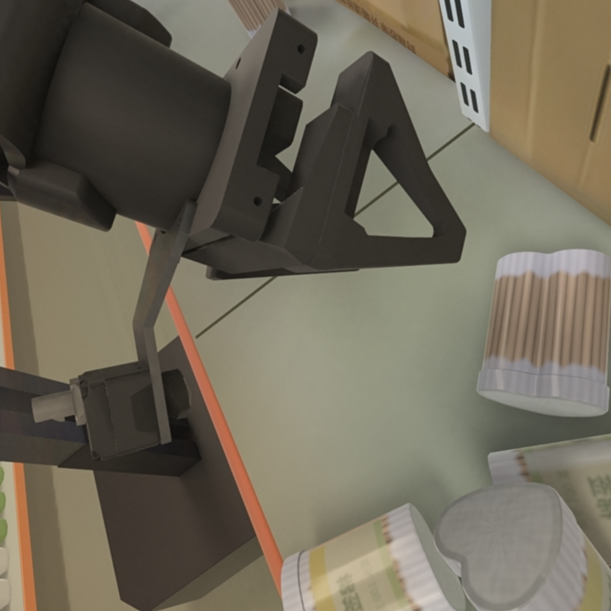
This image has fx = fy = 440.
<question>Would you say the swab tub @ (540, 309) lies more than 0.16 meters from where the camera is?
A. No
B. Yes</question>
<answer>B. Yes</answer>
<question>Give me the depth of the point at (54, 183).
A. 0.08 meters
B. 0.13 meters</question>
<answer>B. 0.13 meters</answer>
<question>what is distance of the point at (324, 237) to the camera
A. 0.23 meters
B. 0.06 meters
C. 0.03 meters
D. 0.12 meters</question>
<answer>D. 0.12 meters</answer>
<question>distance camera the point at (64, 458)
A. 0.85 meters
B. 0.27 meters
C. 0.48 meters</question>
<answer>A. 0.85 meters</answer>
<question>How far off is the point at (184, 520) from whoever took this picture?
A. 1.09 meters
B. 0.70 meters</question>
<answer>A. 1.09 meters</answer>
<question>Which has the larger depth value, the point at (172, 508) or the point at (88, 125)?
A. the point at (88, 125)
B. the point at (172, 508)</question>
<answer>B. the point at (172, 508)</answer>
